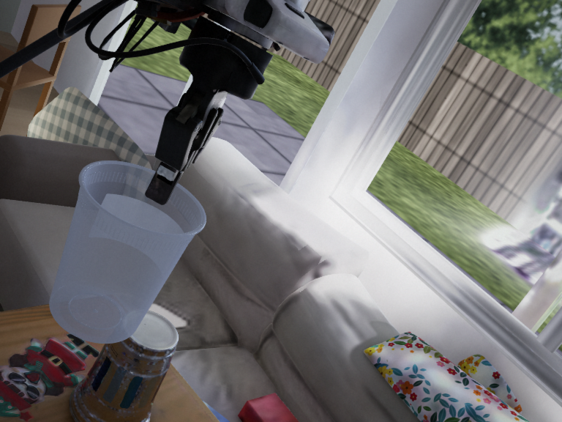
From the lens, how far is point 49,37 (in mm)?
1170

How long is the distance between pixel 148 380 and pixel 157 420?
10.1cm

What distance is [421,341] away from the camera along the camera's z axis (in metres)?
1.771

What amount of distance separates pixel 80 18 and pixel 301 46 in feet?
2.721

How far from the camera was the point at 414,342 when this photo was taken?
1.753m

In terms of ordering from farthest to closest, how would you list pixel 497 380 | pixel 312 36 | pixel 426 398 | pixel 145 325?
1. pixel 497 380
2. pixel 426 398
3. pixel 145 325
4. pixel 312 36

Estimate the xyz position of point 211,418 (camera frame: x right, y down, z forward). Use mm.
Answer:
(-88, 262, 759)

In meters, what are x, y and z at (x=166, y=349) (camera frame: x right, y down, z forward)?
(-0.121, 0.146, 0.634)

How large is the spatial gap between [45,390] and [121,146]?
182.3cm

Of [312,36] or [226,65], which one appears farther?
[226,65]

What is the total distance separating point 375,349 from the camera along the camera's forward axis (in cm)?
175.3

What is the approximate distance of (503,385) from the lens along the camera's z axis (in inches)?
69.02

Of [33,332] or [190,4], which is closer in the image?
[190,4]

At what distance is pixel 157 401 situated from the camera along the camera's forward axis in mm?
740

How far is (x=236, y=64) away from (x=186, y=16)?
80mm

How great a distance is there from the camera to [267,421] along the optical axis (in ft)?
5.296

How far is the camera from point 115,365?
2.065 ft

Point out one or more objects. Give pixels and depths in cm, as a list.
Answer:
- flowered pillow (459, 400): 157.2 cm
- frosted cup (127, 256): 49.8 cm
